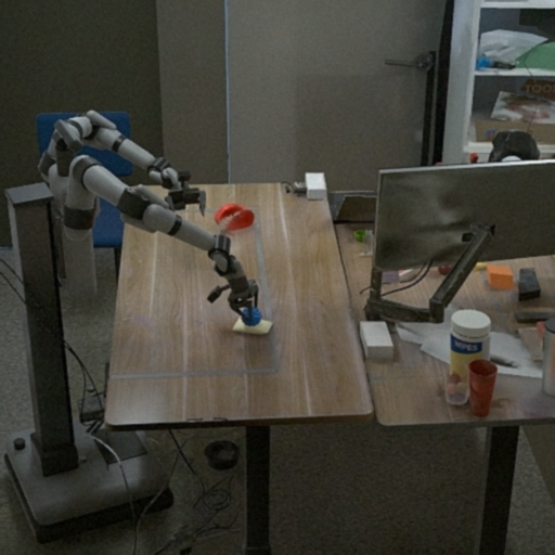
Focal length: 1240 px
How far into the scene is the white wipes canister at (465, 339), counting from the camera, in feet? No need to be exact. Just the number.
11
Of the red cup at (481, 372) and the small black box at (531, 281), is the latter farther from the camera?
yep
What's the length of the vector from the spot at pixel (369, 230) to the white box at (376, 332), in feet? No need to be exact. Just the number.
2
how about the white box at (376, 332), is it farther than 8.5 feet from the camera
yep
